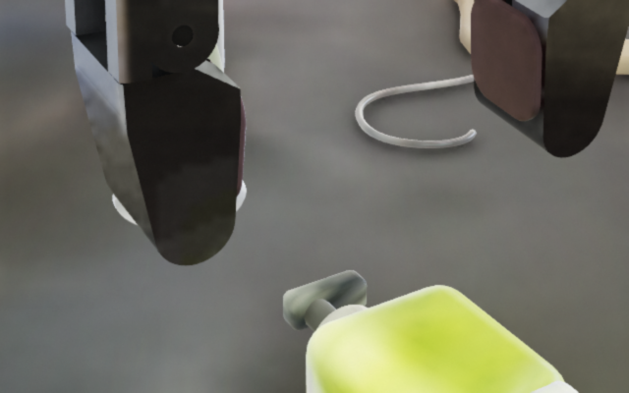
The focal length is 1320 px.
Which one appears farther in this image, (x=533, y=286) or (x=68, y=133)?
(x=68, y=133)

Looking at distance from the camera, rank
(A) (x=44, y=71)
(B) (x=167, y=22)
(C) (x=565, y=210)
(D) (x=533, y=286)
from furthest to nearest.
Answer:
(A) (x=44, y=71) → (C) (x=565, y=210) → (D) (x=533, y=286) → (B) (x=167, y=22)

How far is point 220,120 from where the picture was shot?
30.2 cm

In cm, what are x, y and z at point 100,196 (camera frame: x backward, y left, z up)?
(-53.9, 8.7, 0.0)

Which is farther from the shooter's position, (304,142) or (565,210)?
(304,142)

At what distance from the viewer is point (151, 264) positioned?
49.4 centimetres

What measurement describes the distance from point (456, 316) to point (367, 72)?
28.8 cm

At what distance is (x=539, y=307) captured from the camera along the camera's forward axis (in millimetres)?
468

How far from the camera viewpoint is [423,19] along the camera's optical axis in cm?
70.2

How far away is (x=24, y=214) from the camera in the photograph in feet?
1.728

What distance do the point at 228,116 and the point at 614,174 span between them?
0.945ft

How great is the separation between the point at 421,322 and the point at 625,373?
99 millimetres

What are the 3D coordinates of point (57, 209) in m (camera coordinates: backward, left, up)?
(-0.530, 0.103, -0.005)

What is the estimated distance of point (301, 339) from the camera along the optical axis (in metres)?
0.452

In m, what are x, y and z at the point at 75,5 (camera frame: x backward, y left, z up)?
(-0.301, 0.054, 0.043)

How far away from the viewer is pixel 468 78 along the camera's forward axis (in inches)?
24.65

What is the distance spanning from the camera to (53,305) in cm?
47.1

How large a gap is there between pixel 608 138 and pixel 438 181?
0.087 meters

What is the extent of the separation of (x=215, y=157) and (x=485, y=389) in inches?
3.81

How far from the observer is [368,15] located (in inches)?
27.85

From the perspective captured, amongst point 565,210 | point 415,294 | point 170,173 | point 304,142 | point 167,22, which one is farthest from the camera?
point 304,142

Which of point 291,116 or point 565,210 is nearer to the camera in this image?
point 565,210

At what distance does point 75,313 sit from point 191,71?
0.642 feet
